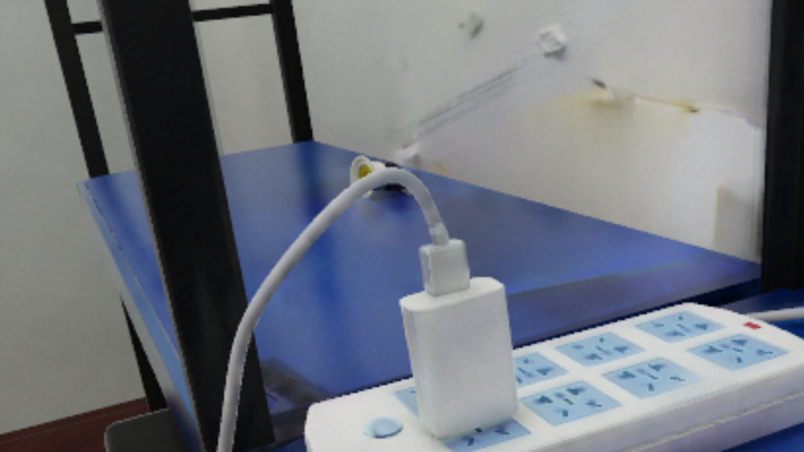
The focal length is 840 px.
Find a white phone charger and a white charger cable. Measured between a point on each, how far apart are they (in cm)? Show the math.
White phone charger: pixel (460, 358), depth: about 32.3 cm
White charger cable: pixel (252, 319), depth: about 29.6 cm
Offset in the image plane: about 7.6 cm
Depth offset = 32.3 - 29.6 = 2.7 cm
Distance = sqrt(offset in the image plane^2 + depth offset^2) = sqrt(7.6^2 + 2.7^2) = 8.1 cm
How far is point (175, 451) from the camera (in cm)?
80.2
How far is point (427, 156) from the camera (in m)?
1.10
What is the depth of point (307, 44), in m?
1.45
